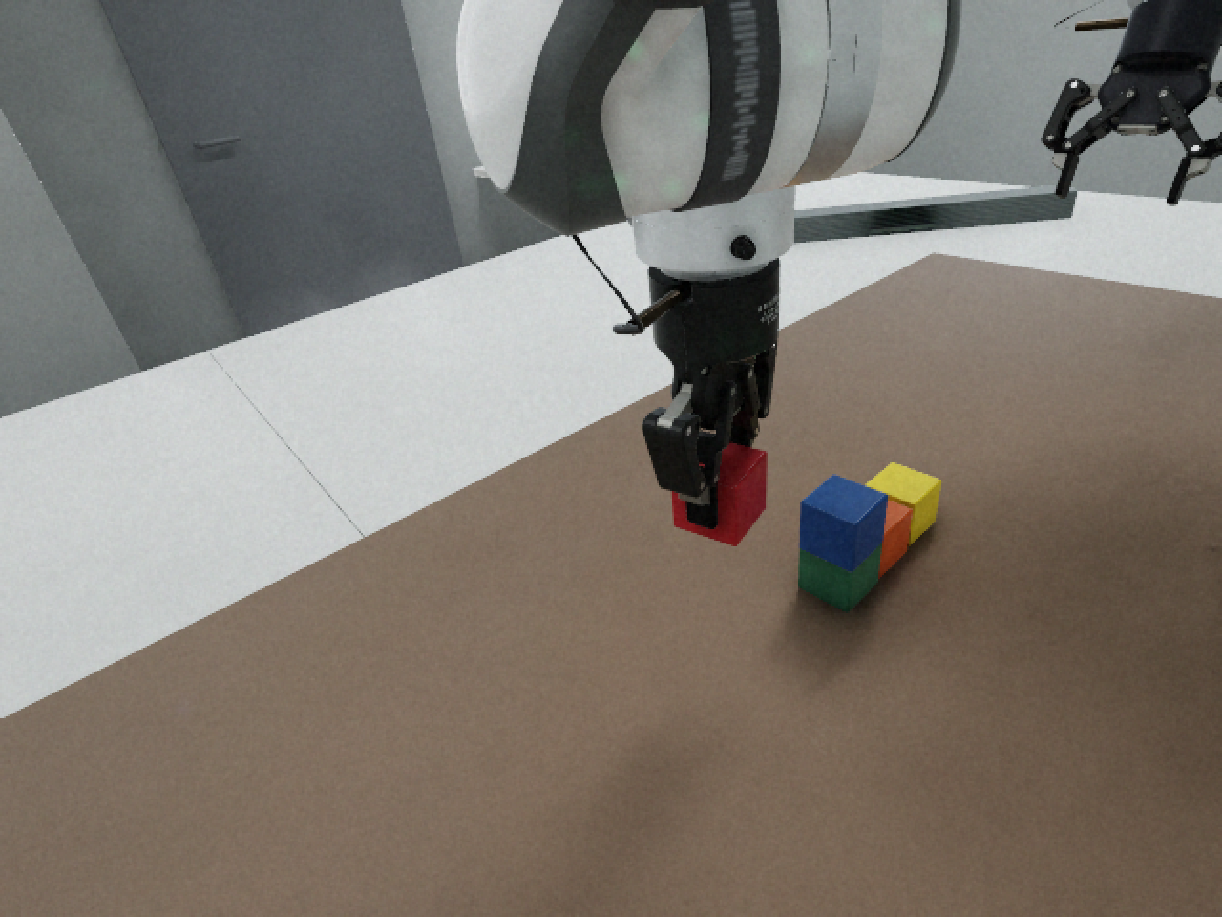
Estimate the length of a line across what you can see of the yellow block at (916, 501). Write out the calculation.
Physical size ≈ 6.6 cm
Endpoints: (891, 464), (931, 523)
Size in pixels = √((931 - 891)² + (523 - 464)²) = 71 px
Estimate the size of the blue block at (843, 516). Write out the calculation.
Physical size ≈ 6.8 cm
Endpoints: (824, 559), (859, 483)
Size in pixels = √((859 - 824)² + (559 - 483)²) = 84 px
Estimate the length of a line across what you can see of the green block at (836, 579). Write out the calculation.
Physical size ≈ 6.7 cm
Endpoints: (798, 582), (878, 576)
Size in pixels = √((878 - 798)² + (582 - 576)²) = 80 px
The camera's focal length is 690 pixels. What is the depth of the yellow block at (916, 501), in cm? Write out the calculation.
Distance = focal length × physical size / size in pixels = 690 × 6.6 / 71 = 64.1 cm
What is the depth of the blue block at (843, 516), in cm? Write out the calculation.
Distance = focal length × physical size / size in pixels = 690 × 6.8 / 84 = 55.9 cm
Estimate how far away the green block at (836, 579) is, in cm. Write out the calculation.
Distance = focal length × physical size / size in pixels = 690 × 6.7 / 80 = 57.8 cm
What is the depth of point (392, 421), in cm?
98.4
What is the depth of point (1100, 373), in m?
0.859
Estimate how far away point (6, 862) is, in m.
0.484
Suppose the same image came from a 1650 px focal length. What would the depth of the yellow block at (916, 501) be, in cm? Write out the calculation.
Distance = focal length × physical size / size in pixels = 1650 × 6.6 / 71 = 153.4 cm
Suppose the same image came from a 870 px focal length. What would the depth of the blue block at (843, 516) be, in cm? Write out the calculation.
Distance = focal length × physical size / size in pixels = 870 × 6.8 / 84 = 70.4 cm
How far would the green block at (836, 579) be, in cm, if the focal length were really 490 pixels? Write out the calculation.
Distance = focal length × physical size / size in pixels = 490 × 6.7 / 80 = 41.0 cm
